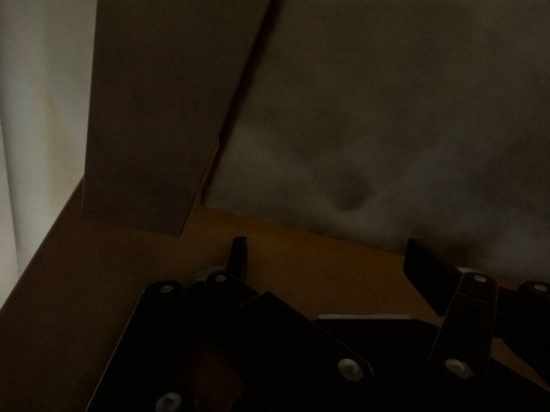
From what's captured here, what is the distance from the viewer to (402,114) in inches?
5.04

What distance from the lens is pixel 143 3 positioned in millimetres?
87

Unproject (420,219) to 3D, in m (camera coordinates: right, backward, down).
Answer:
(0.089, -0.177, 0.008)

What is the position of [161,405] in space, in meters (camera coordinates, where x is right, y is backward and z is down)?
(-0.024, -0.062, 0.043)

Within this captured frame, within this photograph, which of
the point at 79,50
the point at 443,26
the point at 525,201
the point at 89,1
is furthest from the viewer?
the point at 79,50

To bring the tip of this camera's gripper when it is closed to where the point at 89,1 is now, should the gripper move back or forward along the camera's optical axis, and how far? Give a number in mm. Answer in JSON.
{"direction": "forward", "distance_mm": 471}

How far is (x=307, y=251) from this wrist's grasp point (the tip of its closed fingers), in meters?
0.030

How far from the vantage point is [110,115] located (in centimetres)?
10.8

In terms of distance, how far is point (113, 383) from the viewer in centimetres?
6.7

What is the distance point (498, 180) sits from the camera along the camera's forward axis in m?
0.163

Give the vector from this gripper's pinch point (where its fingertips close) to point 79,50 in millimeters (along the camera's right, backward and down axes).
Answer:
(-498, -530, -397)

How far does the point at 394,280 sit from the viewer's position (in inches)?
8.52

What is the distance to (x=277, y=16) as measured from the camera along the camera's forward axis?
0.322ft

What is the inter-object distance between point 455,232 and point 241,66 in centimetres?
17.1

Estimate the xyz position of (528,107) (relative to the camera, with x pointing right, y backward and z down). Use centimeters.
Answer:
(11.6, -13.3, -4.5)

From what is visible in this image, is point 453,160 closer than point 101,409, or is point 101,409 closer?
point 101,409

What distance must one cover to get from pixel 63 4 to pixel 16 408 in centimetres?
84.2

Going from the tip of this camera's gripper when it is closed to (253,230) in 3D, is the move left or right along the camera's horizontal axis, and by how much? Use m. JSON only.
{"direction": "left", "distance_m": 0.042}

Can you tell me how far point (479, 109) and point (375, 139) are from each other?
1.87 inches

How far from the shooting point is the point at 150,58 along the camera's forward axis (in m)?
0.097

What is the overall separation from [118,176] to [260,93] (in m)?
0.071

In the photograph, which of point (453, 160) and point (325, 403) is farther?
point (453, 160)

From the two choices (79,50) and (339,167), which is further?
(79,50)

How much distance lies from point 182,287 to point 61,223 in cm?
7.5

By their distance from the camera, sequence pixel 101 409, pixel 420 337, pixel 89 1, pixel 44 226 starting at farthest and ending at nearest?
pixel 44 226 > pixel 89 1 > pixel 420 337 > pixel 101 409

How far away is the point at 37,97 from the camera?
2.489 ft

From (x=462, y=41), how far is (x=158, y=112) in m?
0.119
